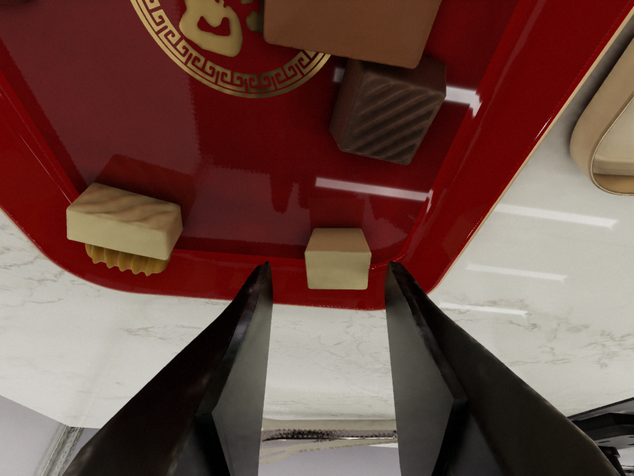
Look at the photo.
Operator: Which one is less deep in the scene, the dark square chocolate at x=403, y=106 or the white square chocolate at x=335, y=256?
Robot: The dark square chocolate.
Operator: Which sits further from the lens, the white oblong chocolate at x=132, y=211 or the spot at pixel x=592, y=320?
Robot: The spot at pixel x=592, y=320.
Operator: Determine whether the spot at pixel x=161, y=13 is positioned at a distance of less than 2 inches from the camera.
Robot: No.
